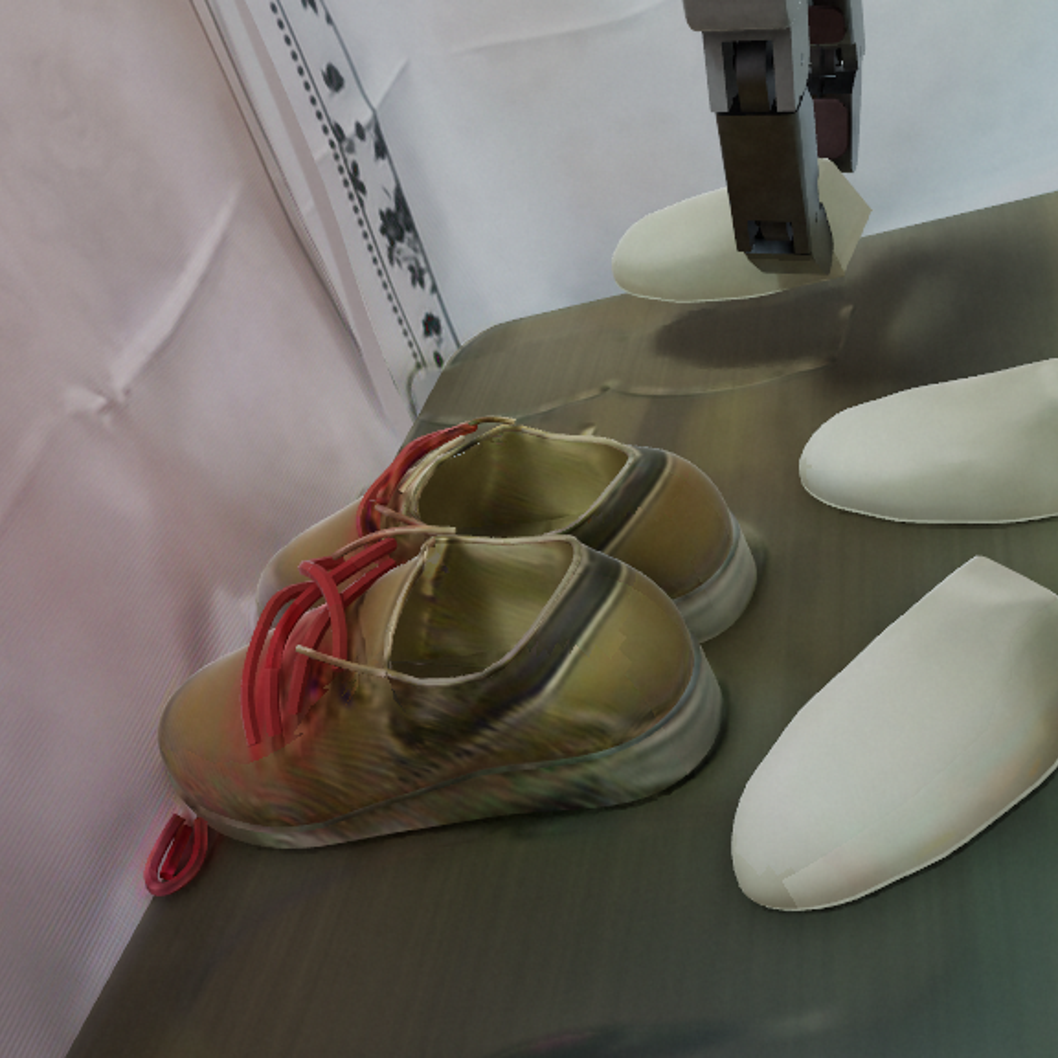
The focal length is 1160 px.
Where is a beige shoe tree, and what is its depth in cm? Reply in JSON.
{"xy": [926, 737], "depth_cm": 38.1}
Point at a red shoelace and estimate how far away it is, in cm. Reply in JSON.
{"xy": [252, 741], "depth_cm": 45.1}
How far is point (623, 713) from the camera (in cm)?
42.9
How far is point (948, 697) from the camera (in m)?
0.384
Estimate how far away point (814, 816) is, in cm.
38.3
